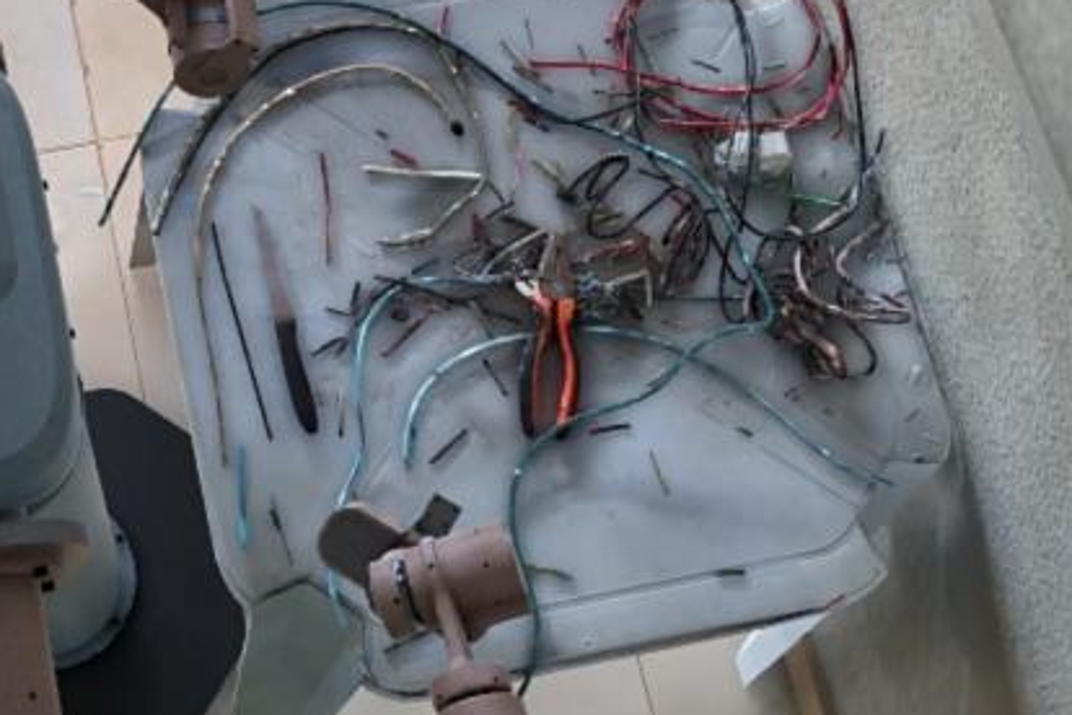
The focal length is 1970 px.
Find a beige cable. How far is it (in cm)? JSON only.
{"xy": [457, 125], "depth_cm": 189.5}
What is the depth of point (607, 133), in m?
1.901
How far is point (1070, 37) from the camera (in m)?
1.500
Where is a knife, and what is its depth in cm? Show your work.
Location: (291, 353)
Edge pixels: (257, 204), (309, 434)
Span in the image = sqrt((309 - 257)^2 + (434 - 204)^2) = 236 px
True span ≈ 22.8 cm
Distance from the camera = focal length * true span / span in the image = 1970 * 22.8 / 236 = 190.3 cm
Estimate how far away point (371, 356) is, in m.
1.821
